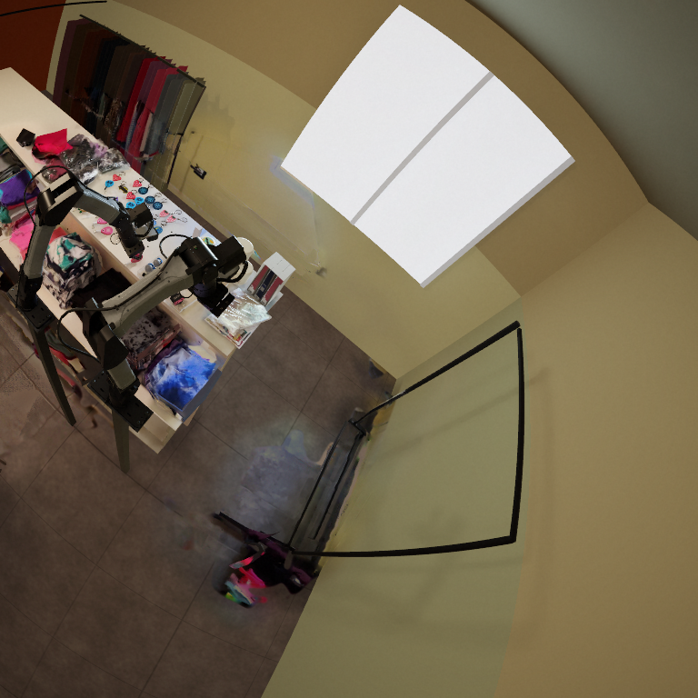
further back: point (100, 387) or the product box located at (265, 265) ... product box located at (265, 265)
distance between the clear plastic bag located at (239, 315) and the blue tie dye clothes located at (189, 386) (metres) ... 0.379
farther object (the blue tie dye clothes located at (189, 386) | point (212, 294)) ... blue tie dye clothes located at (189, 386)
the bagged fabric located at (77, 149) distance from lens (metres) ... 1.030
